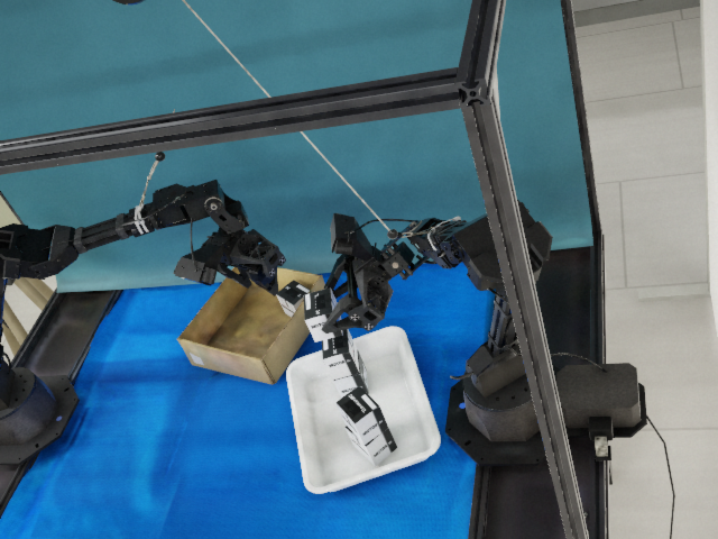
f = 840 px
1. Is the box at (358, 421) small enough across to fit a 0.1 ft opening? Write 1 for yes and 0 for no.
0
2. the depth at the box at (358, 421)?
4.2 ft
